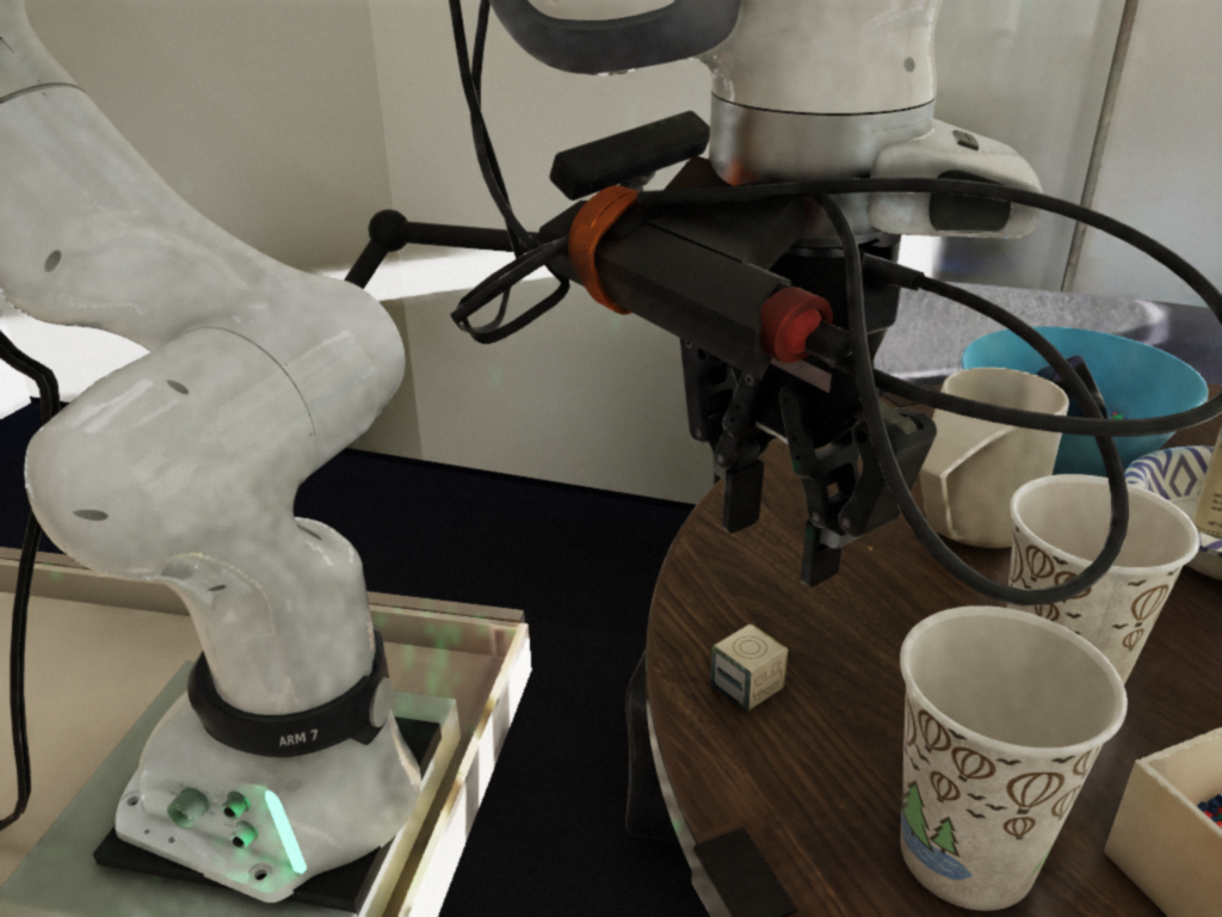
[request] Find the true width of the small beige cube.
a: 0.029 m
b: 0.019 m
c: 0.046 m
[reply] c
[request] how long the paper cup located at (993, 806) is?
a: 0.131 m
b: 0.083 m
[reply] a
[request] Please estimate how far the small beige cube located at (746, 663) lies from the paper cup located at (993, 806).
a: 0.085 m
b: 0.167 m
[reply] b
